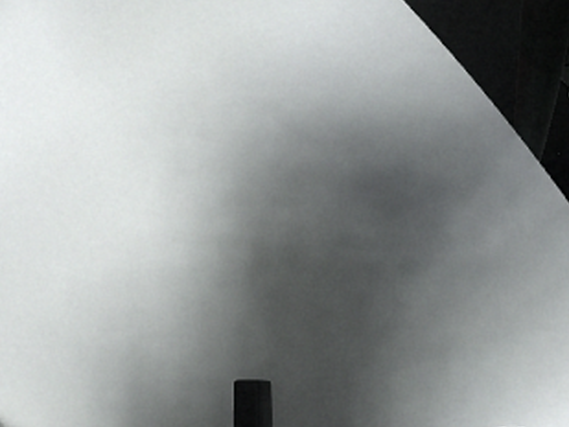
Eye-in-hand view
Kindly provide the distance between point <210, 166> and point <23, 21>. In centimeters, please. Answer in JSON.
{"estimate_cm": 18.0}

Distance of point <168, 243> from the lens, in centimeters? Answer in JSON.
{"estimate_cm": 23.5}

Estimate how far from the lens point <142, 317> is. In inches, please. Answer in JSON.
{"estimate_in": 9.1}

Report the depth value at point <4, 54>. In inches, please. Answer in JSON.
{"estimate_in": 12.1}

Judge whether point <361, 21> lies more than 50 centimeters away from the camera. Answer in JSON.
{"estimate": false}

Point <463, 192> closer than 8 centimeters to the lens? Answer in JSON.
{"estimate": false}

